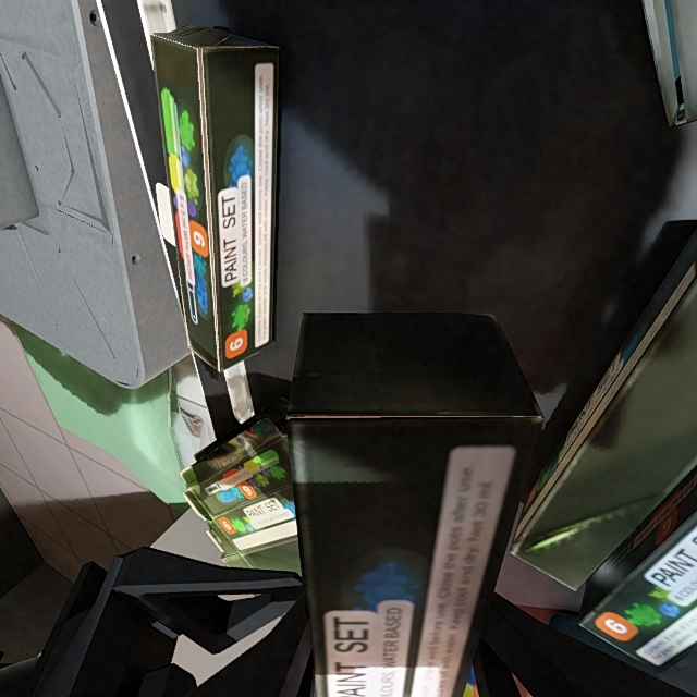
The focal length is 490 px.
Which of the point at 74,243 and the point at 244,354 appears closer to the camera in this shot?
the point at 244,354

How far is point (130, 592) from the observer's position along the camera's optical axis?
0.208 meters

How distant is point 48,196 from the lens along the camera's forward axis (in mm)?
414

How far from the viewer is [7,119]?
0.388 meters

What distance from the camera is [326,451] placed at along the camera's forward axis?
84 mm

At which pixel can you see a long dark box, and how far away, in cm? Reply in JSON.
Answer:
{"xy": [607, 489], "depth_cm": 20.4}

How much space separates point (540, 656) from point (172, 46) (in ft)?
0.781

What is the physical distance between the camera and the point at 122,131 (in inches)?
14.11

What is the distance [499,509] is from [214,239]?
7.82 inches

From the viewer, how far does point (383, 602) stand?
11.2 cm

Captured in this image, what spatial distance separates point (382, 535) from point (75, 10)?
36.2 centimetres

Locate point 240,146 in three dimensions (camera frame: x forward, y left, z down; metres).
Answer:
(0.231, 0.051, -0.095)

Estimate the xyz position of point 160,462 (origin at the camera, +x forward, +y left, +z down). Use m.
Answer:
(1.036, 0.396, 0.240)

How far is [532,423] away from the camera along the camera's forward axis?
0.081 metres

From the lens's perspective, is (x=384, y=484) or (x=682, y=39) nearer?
(x=384, y=484)

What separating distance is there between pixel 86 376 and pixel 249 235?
1015 mm

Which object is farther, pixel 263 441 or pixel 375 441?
pixel 263 441

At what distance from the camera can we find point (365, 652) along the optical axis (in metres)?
0.125
